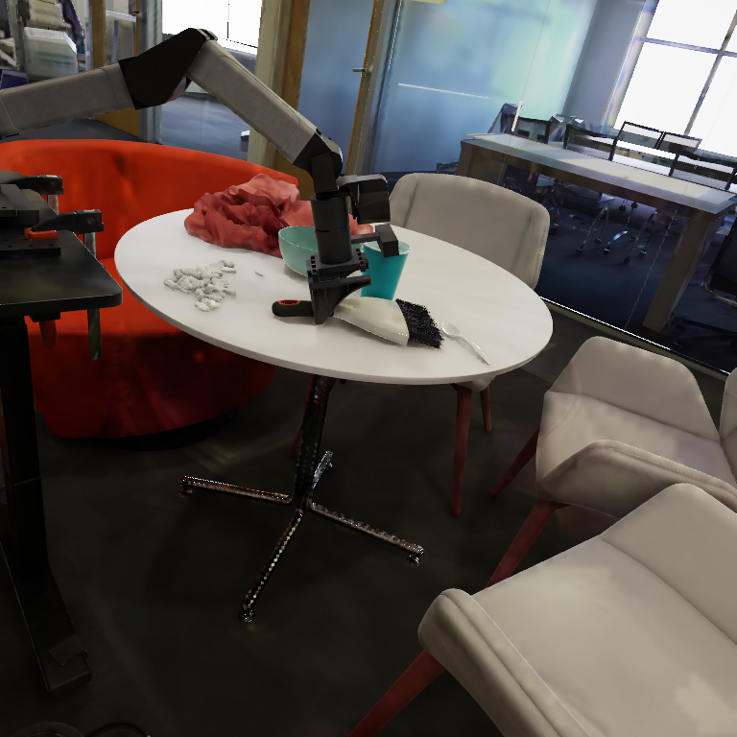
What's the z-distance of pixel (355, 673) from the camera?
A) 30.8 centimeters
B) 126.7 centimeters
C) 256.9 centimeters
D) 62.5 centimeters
B
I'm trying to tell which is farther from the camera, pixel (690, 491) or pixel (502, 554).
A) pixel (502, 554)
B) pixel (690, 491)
A
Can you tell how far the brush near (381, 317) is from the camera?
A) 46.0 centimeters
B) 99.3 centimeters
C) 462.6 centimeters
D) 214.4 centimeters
B
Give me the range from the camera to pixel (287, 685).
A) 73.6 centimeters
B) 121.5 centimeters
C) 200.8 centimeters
B
